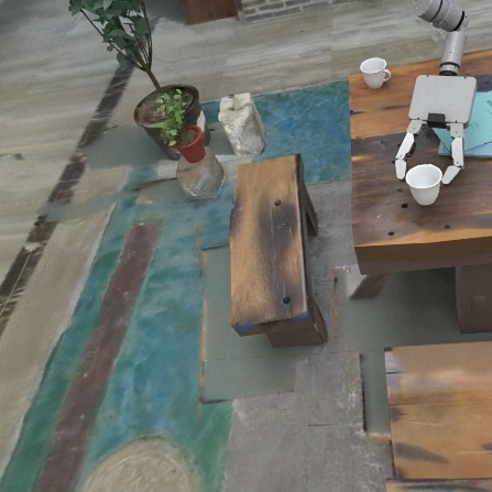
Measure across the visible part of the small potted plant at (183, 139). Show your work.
True size ~ 33.9 cm
Endpoints: (162, 103), (197, 161)
Apparent size = sqrt((197 - 162)**2 + (161 - 103)**2) = 68 px
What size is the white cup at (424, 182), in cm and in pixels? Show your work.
True size ~ 10.4 cm
Endpoints: (424, 165), (424, 204)
Apparent size = 204 - 165 = 39 px
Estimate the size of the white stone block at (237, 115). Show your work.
True size ~ 34.4 cm
Endpoints: (229, 94), (253, 152)
Apparent size = sqrt((253 - 229)**2 + (152 - 94)**2) = 63 px
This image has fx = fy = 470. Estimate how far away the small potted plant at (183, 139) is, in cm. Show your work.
Depth = focal length * true size / apparent size = 470 * 33.9 / 68 = 234.3 cm
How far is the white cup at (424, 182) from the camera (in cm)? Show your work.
Depth = focal length * true size / apparent size = 470 * 10.4 / 39 = 125.3 cm
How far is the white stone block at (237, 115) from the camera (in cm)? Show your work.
Depth = focal length * true size / apparent size = 470 * 34.4 / 63 = 256.6 cm
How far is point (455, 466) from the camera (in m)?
1.173
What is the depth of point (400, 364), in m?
1.360
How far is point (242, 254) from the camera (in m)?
1.751
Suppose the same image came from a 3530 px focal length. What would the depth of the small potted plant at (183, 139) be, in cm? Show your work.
Depth = focal length * true size / apparent size = 3530 * 33.9 / 68 = 1759.8 cm
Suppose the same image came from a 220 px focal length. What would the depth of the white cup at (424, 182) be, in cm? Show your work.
Depth = focal length * true size / apparent size = 220 * 10.4 / 39 = 58.7 cm
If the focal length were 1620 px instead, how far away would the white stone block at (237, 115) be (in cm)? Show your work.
Depth = focal length * true size / apparent size = 1620 * 34.4 / 63 = 884.6 cm
